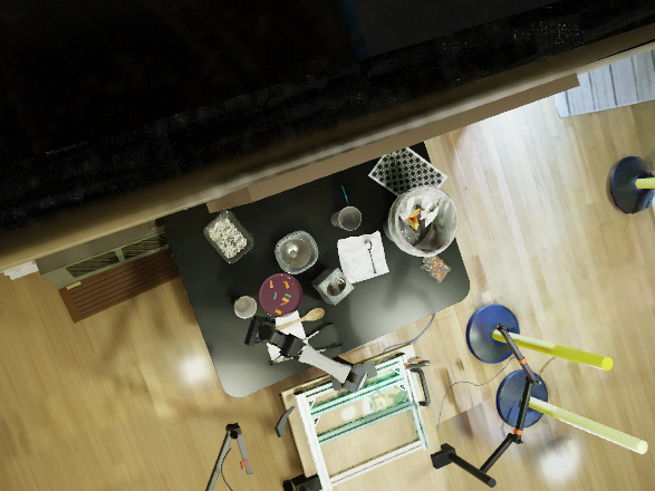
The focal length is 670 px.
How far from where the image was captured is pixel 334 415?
9.326 feet

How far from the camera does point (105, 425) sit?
3.319 metres

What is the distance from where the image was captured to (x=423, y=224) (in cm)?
285.8

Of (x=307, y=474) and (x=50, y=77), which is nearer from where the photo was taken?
(x=307, y=474)

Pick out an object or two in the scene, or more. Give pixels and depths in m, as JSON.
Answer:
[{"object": "clear plastic container", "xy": [227, 213], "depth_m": 2.689}, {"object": "belt post", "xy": [484, 325], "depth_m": 3.889}, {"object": "white bin liner", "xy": [449, 224], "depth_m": 2.777}, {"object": "purple plate", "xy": [268, 291], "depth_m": 2.803}, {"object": "small bowl", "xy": [298, 253], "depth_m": 2.834}, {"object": "crumpled white napkin", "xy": [347, 249], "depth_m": 2.903}]

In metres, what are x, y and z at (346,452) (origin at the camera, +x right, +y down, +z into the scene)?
(0.081, 0.876, 2.861)

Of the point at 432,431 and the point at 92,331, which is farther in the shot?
the point at 92,331

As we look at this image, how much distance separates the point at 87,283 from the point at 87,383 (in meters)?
0.482

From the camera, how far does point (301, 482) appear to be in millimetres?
2776

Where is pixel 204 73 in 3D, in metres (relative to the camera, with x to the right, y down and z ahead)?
(-0.626, -0.879, 3.441)

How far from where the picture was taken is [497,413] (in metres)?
3.967

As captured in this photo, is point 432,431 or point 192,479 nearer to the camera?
point 432,431

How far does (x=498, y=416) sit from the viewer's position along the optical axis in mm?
3969

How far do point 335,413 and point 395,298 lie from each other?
559 millimetres

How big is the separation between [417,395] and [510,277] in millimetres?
1322

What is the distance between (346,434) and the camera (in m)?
2.820

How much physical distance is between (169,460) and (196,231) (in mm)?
1359

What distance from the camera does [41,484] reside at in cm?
323.7
